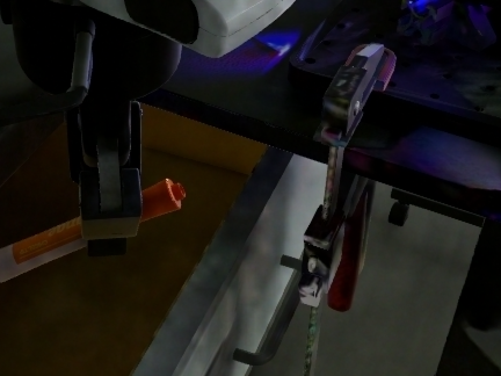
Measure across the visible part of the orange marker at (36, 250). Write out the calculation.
Real span ≈ 1.7 cm
Opposite edges: (31, 236), (42, 264)
Span in the image = √((42 − 31)² + (264 − 236)²) = 30 px
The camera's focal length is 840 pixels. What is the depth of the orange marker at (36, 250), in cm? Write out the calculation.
Depth = focal length × real span / span in the image = 840 × 1.7 / 30 = 47.6 cm
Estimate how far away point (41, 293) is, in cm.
64.9
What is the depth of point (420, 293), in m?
1.65
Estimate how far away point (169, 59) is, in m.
0.36
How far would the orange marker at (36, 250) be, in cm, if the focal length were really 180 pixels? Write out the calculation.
Depth = focal length × real span / span in the image = 180 × 1.7 / 30 = 10.2 cm
